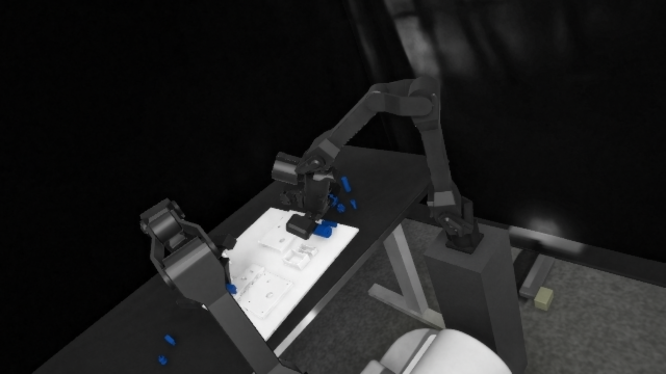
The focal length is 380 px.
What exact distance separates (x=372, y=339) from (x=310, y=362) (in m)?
0.302

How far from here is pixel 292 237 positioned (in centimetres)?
110.0

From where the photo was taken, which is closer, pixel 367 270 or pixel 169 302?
pixel 169 302

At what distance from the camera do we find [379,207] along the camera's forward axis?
110.5cm

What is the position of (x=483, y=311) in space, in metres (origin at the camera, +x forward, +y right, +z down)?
(0.879, 0.344, 0.284)

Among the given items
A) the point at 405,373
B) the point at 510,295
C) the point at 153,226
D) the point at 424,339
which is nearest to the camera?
the point at 153,226

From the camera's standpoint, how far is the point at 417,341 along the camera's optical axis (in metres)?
1.333

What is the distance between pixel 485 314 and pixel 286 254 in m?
0.510

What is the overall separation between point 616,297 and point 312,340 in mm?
1305

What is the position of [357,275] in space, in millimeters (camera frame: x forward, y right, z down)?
(2109, 134, 488)

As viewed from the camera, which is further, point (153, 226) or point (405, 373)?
point (405, 373)

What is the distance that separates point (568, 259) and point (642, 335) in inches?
15.72

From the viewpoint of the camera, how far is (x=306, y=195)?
898 mm

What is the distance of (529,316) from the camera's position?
5.204ft

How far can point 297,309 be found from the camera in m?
0.895

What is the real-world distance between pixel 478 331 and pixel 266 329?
20.26 inches

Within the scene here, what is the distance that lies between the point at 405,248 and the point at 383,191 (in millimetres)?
474

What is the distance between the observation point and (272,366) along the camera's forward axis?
22.77 inches

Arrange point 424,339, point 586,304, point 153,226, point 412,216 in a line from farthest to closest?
point 412,216
point 586,304
point 424,339
point 153,226

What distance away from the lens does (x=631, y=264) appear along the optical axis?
159.5cm

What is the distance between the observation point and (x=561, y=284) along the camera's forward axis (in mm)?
1653

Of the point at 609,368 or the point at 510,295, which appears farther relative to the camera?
the point at 609,368

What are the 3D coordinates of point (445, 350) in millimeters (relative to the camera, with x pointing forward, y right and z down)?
(703, 206, 300)
